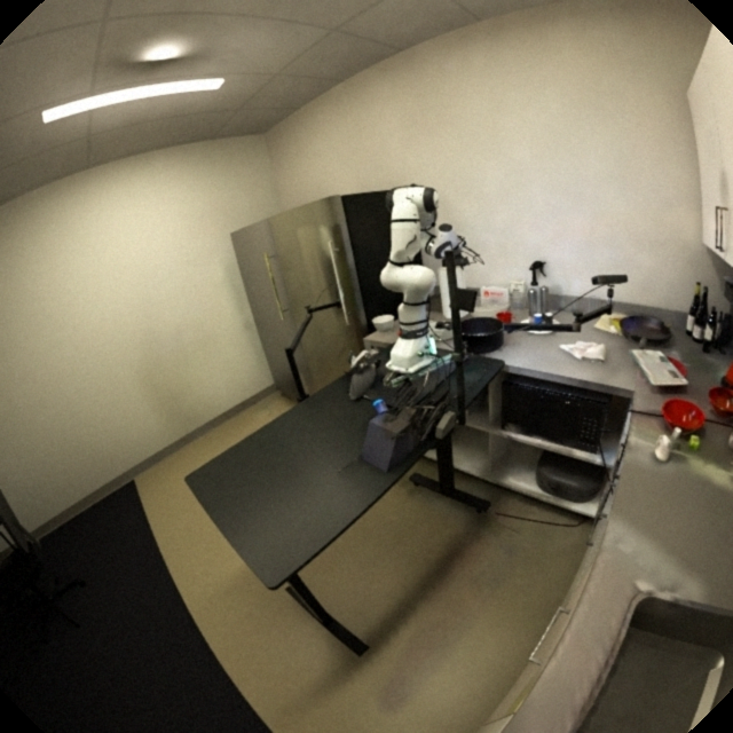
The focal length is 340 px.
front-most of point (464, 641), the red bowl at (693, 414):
red bowl at (693, 414)
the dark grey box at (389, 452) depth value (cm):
90.5
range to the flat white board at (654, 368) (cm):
97.8
